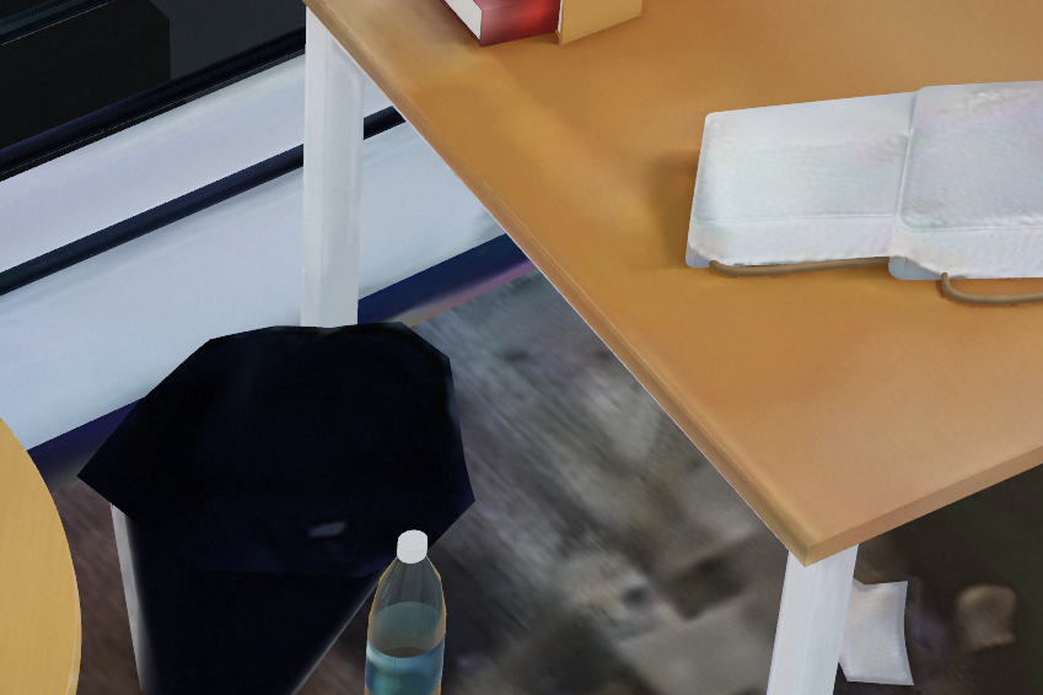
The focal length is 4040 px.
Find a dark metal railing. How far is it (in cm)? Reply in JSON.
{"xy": [102, 122], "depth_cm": 468.3}
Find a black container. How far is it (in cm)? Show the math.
Pixel: (297, 483)
Edges: (132, 639), (416, 334)
Apparent size = √((416 - 132)² + (639 - 334)²) = 417 px
True size ≈ 47.6 cm
Distance = focal length × true size / apparent size = 4040 × 47.6 / 417 = 461.2 cm
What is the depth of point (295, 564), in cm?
434.9
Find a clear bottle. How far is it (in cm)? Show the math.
Pixel: (408, 582)
Edges: (366, 652), (443, 658)
Apparent size = √((443 - 366)² + (658 - 652)²) = 77 px
True size ≈ 8.6 cm
Distance = focal length × true size / apparent size = 4040 × 8.6 / 77 = 451.2 cm
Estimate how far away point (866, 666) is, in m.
4.70
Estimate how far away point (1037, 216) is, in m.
4.00
